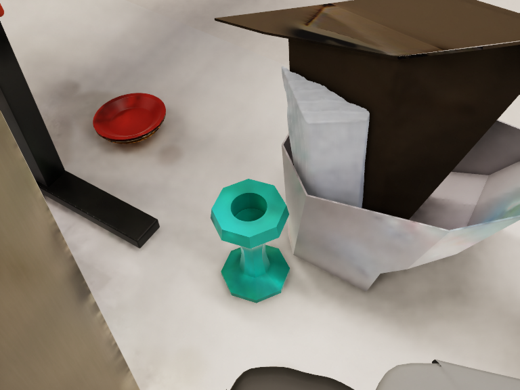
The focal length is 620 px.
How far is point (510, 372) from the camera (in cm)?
109.1
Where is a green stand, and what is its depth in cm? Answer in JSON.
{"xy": [262, 276], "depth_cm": 120.8}
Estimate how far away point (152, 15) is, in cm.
183.7
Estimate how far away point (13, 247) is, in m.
0.668
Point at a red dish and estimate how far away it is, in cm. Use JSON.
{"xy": [118, 110], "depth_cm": 154.3}
